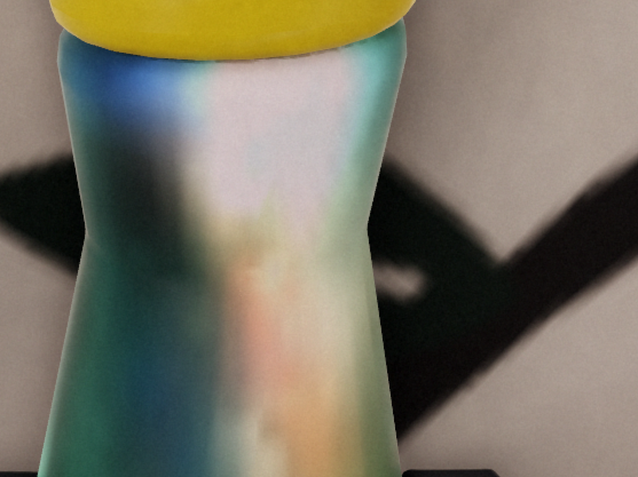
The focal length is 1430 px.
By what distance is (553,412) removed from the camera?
0.420 feet

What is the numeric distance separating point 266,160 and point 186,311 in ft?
0.038

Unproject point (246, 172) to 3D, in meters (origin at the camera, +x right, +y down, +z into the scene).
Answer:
(-0.004, -0.004, 0.085)

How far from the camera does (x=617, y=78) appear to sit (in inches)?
4.57

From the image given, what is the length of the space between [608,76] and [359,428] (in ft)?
0.124

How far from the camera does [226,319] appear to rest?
8.9 centimetres

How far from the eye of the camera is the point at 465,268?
121 millimetres

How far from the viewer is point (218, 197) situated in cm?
8.6

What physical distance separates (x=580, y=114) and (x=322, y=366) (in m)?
0.036

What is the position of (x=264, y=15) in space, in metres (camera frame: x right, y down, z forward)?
(-0.003, -0.012, 0.080)

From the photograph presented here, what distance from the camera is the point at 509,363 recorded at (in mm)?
125

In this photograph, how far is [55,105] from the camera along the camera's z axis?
109 mm

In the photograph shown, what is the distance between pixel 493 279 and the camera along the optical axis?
122 millimetres

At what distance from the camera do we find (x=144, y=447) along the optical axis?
0.302 ft

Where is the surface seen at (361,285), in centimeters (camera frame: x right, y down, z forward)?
(0.3, 0.3, 9.5)
